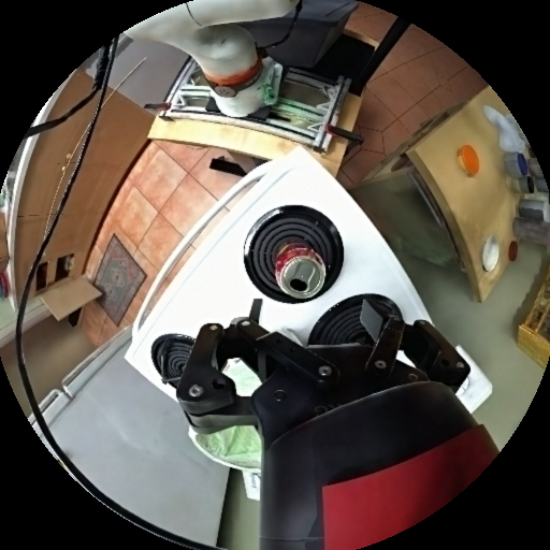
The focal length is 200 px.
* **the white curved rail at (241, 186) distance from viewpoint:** 39.0 cm
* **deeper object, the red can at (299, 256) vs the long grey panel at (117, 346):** The long grey panel
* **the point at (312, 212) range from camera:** 33.9 cm
